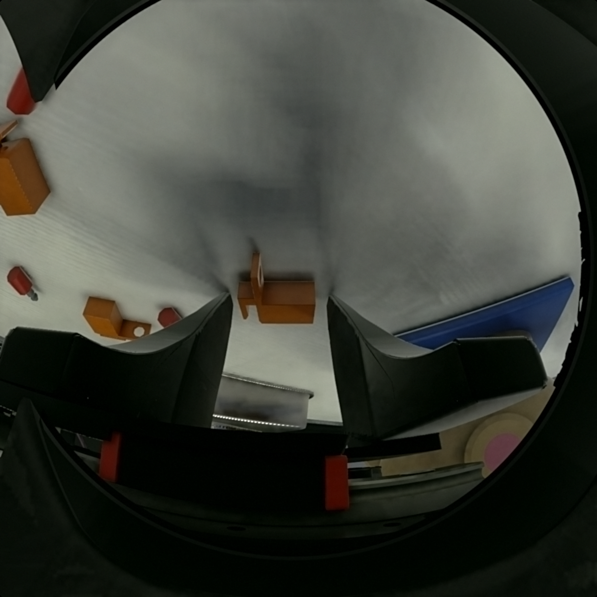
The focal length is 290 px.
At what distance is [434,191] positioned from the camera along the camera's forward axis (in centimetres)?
9.7

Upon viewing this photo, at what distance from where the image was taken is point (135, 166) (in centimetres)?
8.4

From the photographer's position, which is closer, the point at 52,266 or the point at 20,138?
the point at 20,138

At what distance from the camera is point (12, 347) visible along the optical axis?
0.115 feet

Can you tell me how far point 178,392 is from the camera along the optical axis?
83mm

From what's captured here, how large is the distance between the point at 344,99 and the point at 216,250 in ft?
0.272

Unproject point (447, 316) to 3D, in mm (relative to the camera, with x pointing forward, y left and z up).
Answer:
(182, -103, -13)

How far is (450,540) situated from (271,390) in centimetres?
31.2

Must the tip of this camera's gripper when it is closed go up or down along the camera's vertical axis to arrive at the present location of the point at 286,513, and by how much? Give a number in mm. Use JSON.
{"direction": "down", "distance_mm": 33}

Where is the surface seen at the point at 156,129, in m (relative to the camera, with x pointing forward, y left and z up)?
(0.074, 0.045, 0.054)

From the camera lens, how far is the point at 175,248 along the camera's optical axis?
0.402 feet

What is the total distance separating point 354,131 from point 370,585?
9.7 cm

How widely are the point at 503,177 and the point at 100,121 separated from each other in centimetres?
14.6

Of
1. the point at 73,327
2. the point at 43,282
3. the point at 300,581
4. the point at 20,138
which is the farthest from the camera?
the point at 73,327

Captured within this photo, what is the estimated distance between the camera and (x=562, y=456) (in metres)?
0.011

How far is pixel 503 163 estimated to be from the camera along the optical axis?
8.1cm

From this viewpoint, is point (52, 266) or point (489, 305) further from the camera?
point (489, 305)

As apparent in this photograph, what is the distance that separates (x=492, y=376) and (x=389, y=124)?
7.6 centimetres

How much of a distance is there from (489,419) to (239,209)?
15.9 centimetres

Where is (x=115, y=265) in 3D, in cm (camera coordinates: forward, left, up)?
(13.0, 9.6, 1.7)

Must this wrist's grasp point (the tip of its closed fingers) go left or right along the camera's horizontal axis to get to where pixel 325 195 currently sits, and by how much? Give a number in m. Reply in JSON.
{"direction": "right", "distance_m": 0.020}

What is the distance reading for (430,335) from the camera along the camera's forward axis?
0.182 metres

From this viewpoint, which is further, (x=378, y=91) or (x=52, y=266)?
(x=52, y=266)

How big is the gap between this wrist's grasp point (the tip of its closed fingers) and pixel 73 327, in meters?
0.189

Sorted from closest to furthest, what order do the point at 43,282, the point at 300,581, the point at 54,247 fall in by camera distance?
1. the point at 300,581
2. the point at 54,247
3. the point at 43,282

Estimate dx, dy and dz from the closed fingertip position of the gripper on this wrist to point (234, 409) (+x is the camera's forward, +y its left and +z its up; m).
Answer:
(0.125, 0.054, -0.115)

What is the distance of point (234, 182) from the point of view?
9.4 cm
